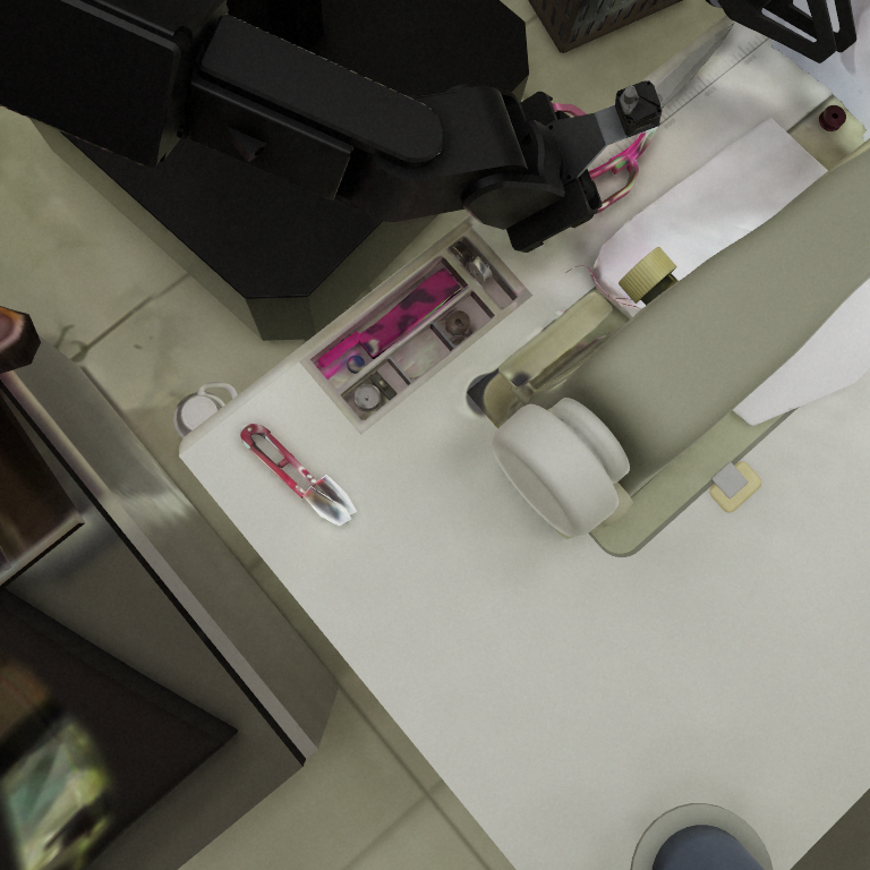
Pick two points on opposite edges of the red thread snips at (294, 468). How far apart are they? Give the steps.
Actual size ≈ 11.0 cm
Endpoints: (246, 424), (350, 519)
Apparent size = √((350 - 246)² + (519 - 424)²) = 141 px
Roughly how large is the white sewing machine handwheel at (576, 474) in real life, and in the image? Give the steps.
Actual size ≈ 8.2 cm
Endpoints: (518, 410), (611, 513)
Apparent size = √((611 - 518)² + (513 - 410)²) = 139 px
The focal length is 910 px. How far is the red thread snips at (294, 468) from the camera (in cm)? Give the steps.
Distance from the camera = focal length · actual size / apparent size = 910 · 11.0 / 141 = 71.0 cm
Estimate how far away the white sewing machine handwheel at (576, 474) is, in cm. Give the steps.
Distance from the camera = focal length · actual size / apparent size = 910 · 8.2 / 139 = 53.7 cm
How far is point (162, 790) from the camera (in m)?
0.751
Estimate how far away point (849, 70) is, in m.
0.811
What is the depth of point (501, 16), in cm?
137.9
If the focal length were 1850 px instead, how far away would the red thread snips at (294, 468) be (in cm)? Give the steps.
Distance from the camera = focal length · actual size / apparent size = 1850 · 11.0 / 141 = 144.3 cm
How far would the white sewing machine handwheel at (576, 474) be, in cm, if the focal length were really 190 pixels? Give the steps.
Distance from the camera = focal length · actual size / apparent size = 190 · 8.2 / 139 = 11.2 cm
